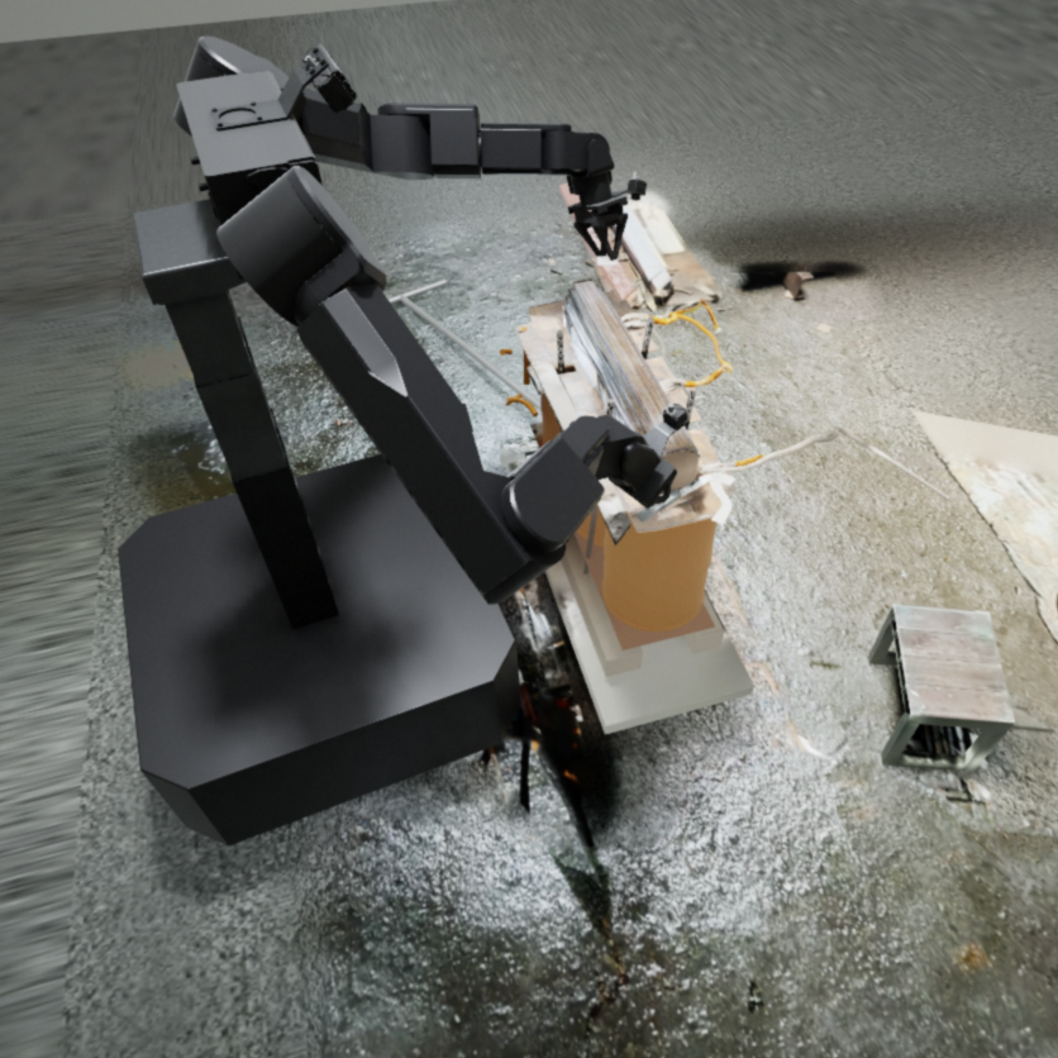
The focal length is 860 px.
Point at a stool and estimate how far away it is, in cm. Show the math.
Position in the image: (943, 678)
Edges: (932, 607), (951, 770)
Size in the image = √((951 − 932)² + (770 − 607)²) = 164 px
Physical size ≈ 29.4 cm
Depth = focal length × physical size ÷ size in the image = 860 × 29.4 ÷ 164 = 154.2 cm
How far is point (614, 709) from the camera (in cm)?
154.9
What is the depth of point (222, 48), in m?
1.077
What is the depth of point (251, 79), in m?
1.028
